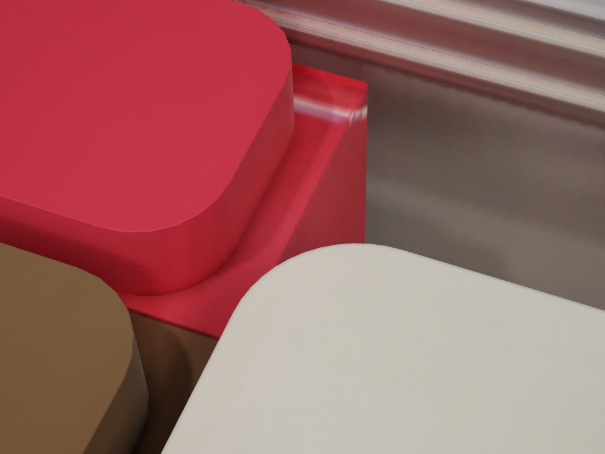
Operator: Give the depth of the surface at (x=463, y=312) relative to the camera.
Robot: That's 360 mm.
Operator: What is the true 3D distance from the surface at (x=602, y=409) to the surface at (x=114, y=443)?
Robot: It comes to 171 mm.
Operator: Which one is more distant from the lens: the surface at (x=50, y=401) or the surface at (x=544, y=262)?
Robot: The surface at (x=544, y=262) is farther.
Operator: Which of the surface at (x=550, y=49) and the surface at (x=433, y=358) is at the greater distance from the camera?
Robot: The surface at (x=550, y=49).
